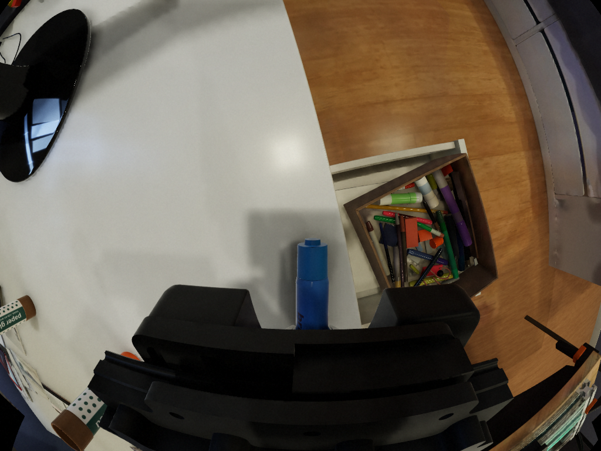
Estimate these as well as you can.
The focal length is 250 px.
1. I need to know: is the red eraser at (409, 225) nearer the camera than the blue cylinder at (318, 306) is?
No.
2. At what distance from the camera does the green glue stick at (414, 196) appear, in cm?
39.1 cm.
3. The computer monitor at (57, 73) is how far from the camera, in cm?
12.6 cm.
4. Who's farther from the camera here, the green pen at (454, 265) or the surface at (166, 9)?
The green pen at (454, 265).
5. Distance of the surface at (228, 228) from camera < 9 cm?
No.
6. How far is the surface at (542, 146) from me, looking through this camera, in cm?
80.0 cm.
